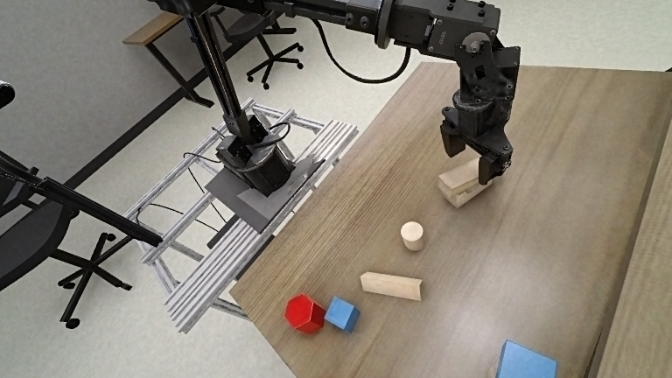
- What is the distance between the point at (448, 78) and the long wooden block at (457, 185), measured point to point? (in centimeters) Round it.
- The distance is about 31 cm.
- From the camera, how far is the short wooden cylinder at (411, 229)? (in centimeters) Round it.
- Around 36 cm.
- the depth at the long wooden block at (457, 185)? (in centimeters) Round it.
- It's roughly 35 cm from the lens.
